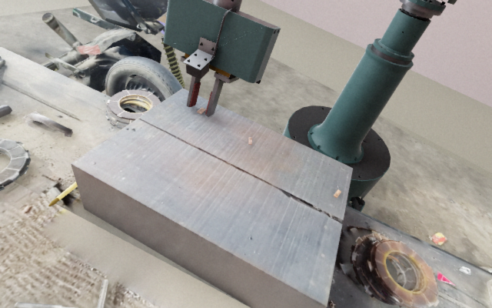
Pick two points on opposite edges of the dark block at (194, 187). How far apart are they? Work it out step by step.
Real span ~ 32.4 cm
Endpoints: (100, 143), (336, 254)
Apparent span = sqrt((336 - 100)**2 + (254 - 143)**2) = 261 px
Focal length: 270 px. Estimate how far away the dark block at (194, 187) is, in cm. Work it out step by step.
Distance = focal length * real span / apparent span = 270 * 32.4 / 261 = 33.5 cm
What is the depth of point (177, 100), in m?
0.46
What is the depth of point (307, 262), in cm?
30.3
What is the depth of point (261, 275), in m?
0.29
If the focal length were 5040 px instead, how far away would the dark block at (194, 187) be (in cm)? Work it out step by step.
Distance = focal length * real span / apparent span = 5040 * 32.4 / 261 = 625.7 cm
